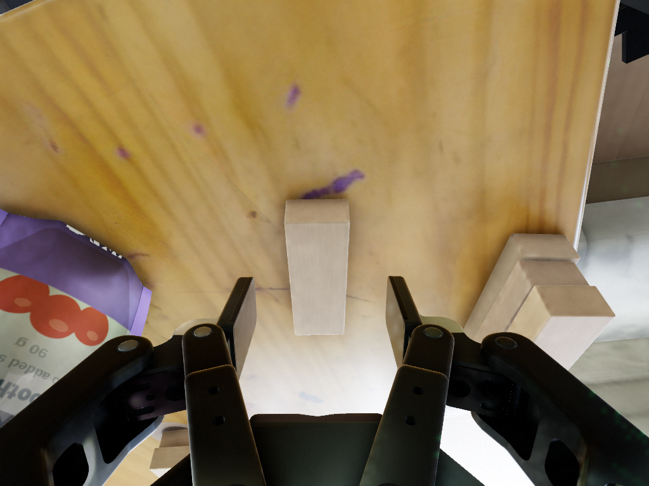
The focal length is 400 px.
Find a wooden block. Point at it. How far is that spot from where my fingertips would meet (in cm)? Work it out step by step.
Where the fingertips would meet: at (320, 294), depth ≈ 16.4 cm
Wooden block: at (314, 221), depth ≈ 15.2 cm
Forward = object depth - fingertip depth = 15.2 - 16.4 = -1.2 cm
Right of the fingertips ≈ -0.2 cm
Down from the fingertips ≈ -2.9 cm
Straight-line distance = sqrt(forward^2 + right^2 + down^2) = sqrt((-1.2)^2 + (-0.2)^2 + (-2.9)^2) = 3.1 cm
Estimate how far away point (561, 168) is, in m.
0.155
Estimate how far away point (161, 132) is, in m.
0.141
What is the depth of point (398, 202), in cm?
16.4
